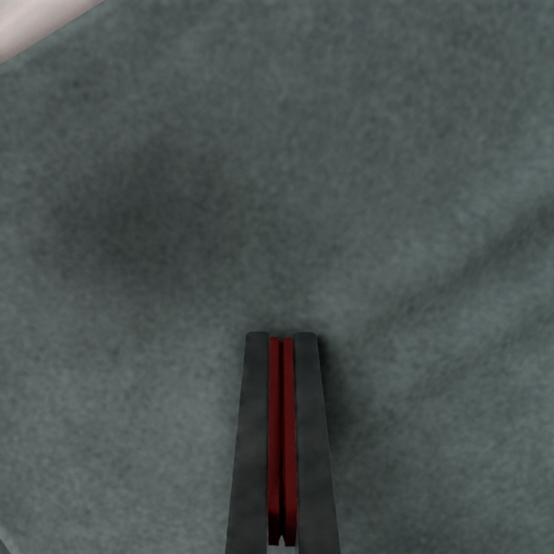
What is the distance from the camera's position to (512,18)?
0.108 metres

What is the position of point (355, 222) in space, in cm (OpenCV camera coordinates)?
(1.8, -1.3, 11.8)

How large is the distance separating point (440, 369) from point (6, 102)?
11.8 cm

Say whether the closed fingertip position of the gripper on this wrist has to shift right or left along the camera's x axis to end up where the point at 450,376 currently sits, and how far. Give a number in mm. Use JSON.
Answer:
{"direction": "right", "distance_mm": 41}

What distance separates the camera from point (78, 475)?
0.131m

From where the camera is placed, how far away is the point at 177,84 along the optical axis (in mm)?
112

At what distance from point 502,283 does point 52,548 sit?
0.133m

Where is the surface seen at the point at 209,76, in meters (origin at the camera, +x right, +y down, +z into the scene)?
(-0.015, -0.044, 0.112)

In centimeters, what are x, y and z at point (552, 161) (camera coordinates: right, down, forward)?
(6.1, -2.6, 11.2)

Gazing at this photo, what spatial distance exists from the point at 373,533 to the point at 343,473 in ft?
0.065

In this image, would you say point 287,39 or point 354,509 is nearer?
point 287,39

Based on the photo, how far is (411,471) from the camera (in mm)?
129

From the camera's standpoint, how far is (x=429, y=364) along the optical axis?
0.121 meters

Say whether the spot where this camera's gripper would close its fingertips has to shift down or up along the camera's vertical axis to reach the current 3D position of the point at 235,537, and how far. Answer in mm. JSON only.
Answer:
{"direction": "down", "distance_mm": 23}

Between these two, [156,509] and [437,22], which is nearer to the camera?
[437,22]

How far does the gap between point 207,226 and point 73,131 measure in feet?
0.122

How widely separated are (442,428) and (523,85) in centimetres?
8.2

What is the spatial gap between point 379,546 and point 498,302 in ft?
0.233

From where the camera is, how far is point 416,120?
112 mm

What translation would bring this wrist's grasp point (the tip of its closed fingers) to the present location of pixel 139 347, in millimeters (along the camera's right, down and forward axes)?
(-34, -2, 2)

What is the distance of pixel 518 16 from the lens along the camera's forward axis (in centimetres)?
10.8

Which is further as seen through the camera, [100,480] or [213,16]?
[100,480]

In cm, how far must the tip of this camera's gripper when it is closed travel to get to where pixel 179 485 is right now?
4.2

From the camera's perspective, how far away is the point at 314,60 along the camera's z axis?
0.361 ft

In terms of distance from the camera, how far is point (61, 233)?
4.67 inches
